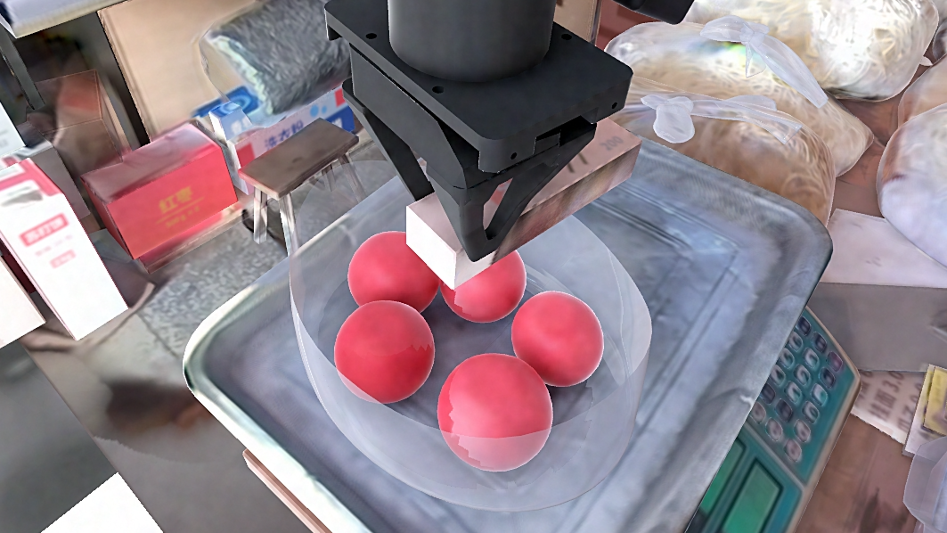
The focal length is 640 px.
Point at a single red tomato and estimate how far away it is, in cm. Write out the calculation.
Position in the image: (401, 340)
Edges: (347, 318), (426, 378)
Span in the image = sqrt((426 - 347)^2 + (378 - 318)^2) = 99 px
Actual span ≈ 5.7 cm
Distance = focal length * actual span / span in the image = 640 * 5.7 / 99 = 36.8 cm
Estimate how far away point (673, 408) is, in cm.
38.5
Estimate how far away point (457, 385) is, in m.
0.340
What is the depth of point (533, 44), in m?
0.208
